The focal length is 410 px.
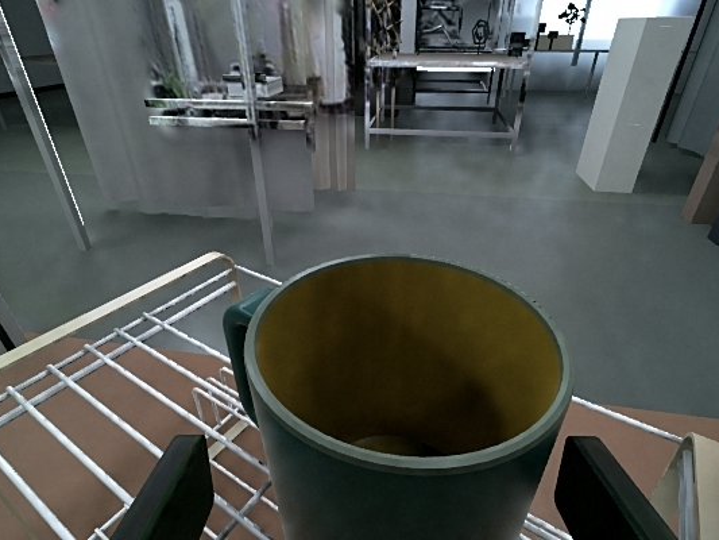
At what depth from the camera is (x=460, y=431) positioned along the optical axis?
0.514 feet

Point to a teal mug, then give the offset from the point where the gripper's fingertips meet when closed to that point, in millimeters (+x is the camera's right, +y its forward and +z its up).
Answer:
(399, 400), offset (10, 53, -9)

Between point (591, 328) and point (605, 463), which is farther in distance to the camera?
point (591, 328)

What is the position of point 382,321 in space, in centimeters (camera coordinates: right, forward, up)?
(0.8, 14.7, -1.9)

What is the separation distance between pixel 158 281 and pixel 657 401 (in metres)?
1.561

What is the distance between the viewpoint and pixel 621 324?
164.1cm

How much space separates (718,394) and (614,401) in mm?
356

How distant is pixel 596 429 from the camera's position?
14.62 inches

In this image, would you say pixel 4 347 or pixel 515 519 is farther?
pixel 4 347

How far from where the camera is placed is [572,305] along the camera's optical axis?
1.753 metres

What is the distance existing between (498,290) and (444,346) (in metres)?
0.034

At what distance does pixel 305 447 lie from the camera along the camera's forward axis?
0.252ft

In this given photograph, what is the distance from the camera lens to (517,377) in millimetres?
121

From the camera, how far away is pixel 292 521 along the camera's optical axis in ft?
0.336

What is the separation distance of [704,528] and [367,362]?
0.125m

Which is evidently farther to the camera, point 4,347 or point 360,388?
point 4,347

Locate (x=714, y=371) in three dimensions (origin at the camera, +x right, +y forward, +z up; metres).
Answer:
(1.240, 1.414, -0.359)

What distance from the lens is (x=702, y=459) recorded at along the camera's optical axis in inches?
6.17
